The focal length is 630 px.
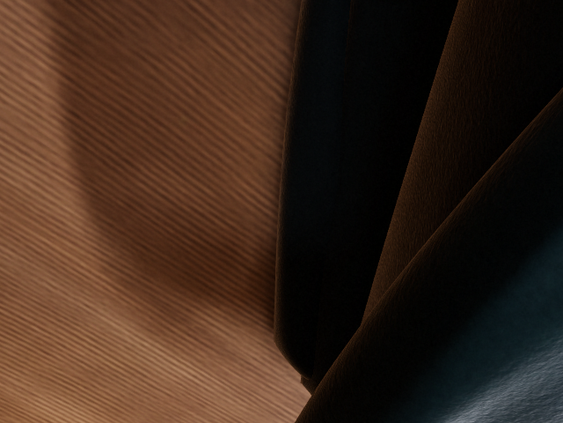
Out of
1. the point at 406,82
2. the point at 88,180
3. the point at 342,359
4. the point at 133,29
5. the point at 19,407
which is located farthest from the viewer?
the point at 19,407

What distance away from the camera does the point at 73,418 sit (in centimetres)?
22.5

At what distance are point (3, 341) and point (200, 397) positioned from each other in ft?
0.222

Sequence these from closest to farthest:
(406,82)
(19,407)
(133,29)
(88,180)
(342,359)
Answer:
(342,359)
(406,82)
(133,29)
(88,180)
(19,407)

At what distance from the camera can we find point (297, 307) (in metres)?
0.179

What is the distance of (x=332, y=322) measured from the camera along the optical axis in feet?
0.573

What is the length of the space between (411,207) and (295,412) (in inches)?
5.34

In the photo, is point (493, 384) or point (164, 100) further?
point (164, 100)

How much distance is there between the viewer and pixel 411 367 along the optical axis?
0.245 feet

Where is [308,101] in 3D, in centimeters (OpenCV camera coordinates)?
(0.6, -2.5, 14.6)

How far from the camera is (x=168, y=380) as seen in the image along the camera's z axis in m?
0.216

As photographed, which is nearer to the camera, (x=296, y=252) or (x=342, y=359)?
(x=342, y=359)

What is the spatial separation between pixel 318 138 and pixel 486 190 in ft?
0.276

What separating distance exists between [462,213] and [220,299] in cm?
13.4

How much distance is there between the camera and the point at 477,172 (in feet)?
0.275

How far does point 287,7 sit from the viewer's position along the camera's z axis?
0.148m

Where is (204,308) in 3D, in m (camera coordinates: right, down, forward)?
(-0.024, 0.031, 0.198)

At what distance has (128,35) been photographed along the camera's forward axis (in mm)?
151

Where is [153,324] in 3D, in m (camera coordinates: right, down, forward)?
(-0.041, 0.036, 0.202)

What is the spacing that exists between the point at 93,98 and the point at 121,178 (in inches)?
0.94

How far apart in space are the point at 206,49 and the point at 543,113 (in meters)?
0.104

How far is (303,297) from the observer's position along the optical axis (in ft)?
0.580

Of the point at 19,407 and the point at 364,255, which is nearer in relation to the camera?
the point at 364,255
